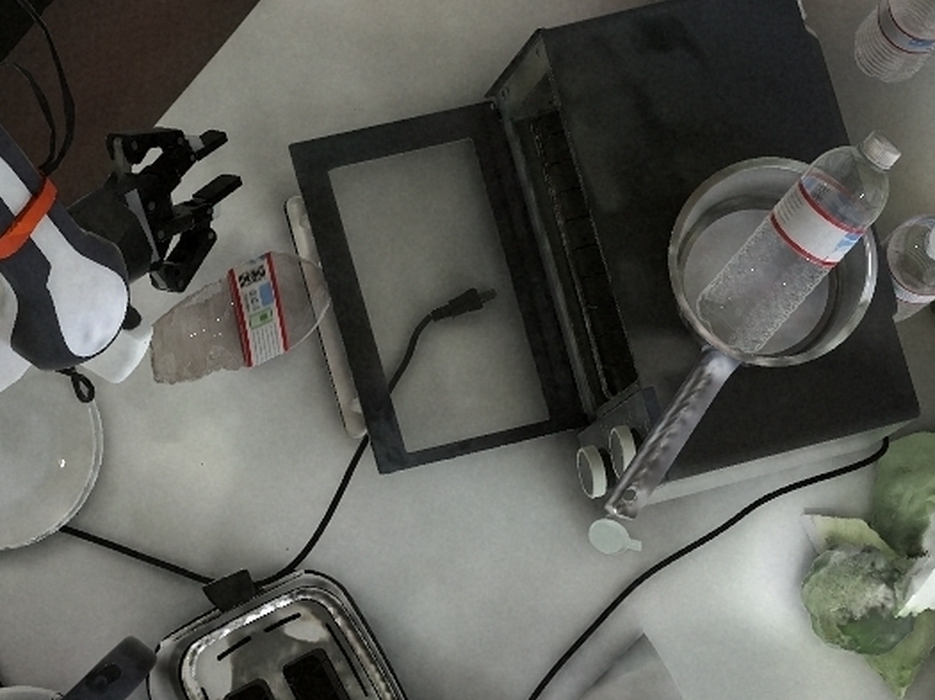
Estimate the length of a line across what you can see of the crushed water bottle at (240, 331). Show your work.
Physical size ≈ 7.6 cm
Endpoints: (217, 279), (256, 365)
Size in the image = √((256 - 217)² + (365 - 279)²) = 94 px
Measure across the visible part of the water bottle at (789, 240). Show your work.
Physical size ≈ 6.1 cm
Endpoints: (764, 218), (827, 274)
Size in the image = √((827 - 764)² + (274 - 218)²) = 84 px
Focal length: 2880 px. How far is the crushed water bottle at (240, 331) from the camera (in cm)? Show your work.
Depth = focal length × physical size / size in the image = 2880 × 7.6 / 94 = 232.9 cm
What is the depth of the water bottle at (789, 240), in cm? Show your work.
Depth = focal length × physical size / size in the image = 2880 × 6.1 / 84 = 209.1 cm
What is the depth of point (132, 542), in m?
2.315
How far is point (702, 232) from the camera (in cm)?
217.5
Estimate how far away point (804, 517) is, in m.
2.349
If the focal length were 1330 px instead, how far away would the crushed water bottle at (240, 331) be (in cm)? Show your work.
Depth = focal length × physical size / size in the image = 1330 × 7.6 / 94 = 107.5 cm
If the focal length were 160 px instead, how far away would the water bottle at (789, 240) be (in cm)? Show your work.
Depth = focal length × physical size / size in the image = 160 × 6.1 / 84 = 11.6 cm
